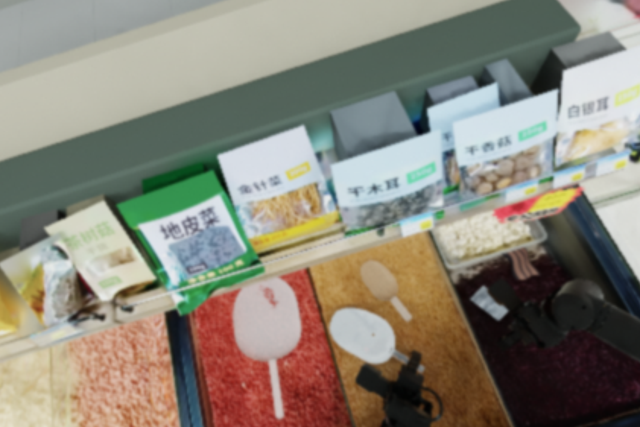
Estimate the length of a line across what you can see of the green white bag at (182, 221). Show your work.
Physical span ~ 21.8 cm
Endpoints: (165, 186), (211, 278)
Span in the image = sqrt((211 - 165)**2 + (278 - 186)**2) = 103 px
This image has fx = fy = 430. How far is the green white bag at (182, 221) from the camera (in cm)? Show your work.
Distance from the camera = focal length * physical span / span in the image = 430 * 21.8 / 103 = 91.0 cm
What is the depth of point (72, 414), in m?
1.291
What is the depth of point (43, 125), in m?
0.924
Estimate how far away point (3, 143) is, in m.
0.940
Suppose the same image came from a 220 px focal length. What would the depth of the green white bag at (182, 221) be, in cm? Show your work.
Distance from the camera = focal length * physical span / span in the image = 220 * 21.8 / 103 = 46.6 cm
